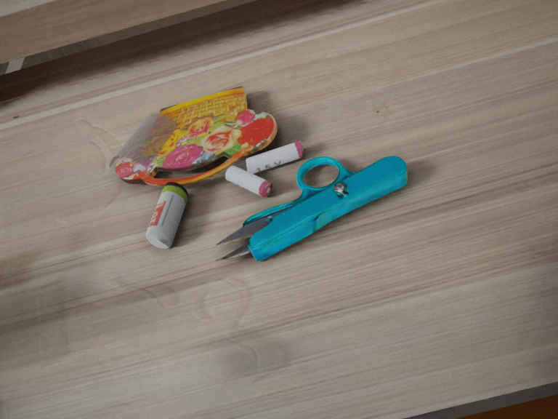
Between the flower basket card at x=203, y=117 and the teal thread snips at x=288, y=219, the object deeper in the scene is the flower basket card.
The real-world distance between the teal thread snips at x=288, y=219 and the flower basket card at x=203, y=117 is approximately 12.5 cm.
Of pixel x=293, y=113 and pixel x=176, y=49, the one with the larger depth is pixel x=176, y=49.
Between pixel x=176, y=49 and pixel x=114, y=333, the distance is 27.5 cm.
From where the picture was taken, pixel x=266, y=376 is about 25.9 cm away.
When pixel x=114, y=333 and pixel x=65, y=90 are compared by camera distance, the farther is pixel x=65, y=90.
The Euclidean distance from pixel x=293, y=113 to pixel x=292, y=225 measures 11.4 cm.
